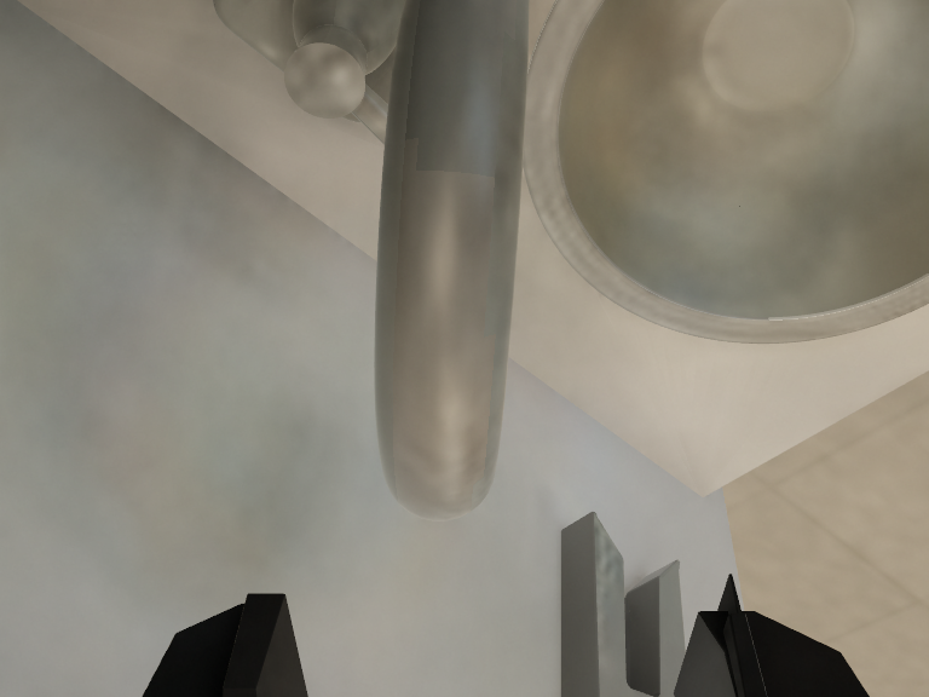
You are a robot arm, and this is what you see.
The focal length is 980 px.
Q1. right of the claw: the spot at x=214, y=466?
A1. Nope.

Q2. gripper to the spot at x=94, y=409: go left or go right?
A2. Left.

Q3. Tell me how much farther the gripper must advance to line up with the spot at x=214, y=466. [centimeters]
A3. 8.6 centimeters.

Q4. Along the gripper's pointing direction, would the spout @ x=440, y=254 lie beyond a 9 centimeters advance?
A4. Nope.

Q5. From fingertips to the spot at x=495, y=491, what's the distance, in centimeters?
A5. 18.3 centimeters.

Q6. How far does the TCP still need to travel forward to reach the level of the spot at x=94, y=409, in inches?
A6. 3.4 inches.

